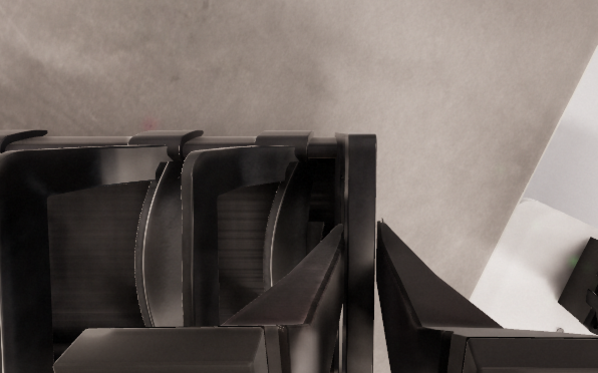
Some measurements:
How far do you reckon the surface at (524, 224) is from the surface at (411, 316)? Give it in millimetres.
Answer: ~201 mm.
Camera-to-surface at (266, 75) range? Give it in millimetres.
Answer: ~231 mm.
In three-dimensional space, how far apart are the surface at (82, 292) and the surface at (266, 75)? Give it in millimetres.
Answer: ~153 mm.
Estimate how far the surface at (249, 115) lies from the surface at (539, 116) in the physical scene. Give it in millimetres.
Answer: ~196 mm.
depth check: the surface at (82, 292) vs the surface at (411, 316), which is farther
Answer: The surface at (82, 292).
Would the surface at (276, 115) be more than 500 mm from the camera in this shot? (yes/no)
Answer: No.
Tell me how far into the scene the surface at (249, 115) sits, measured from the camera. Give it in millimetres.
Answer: ~238 mm.
